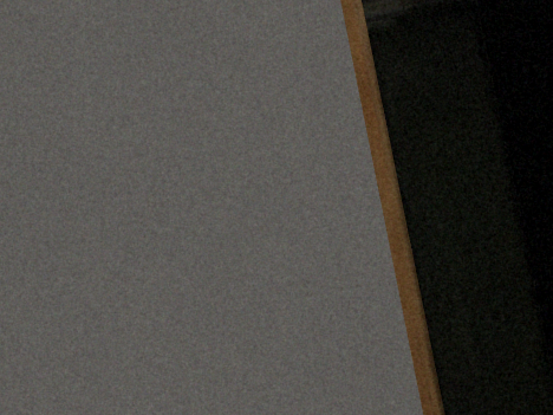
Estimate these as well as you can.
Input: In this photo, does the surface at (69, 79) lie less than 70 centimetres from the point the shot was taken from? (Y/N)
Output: Y.
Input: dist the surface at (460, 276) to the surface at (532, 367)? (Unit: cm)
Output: ~14.9 centimetres.
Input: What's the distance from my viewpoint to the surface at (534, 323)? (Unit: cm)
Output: ~187.4 centimetres.
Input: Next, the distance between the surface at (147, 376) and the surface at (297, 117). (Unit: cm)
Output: ~16.3 centimetres.
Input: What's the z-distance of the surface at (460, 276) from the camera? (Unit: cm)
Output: ~190.7 centimetres.
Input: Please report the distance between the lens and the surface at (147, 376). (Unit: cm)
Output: ~35.9 centimetres.
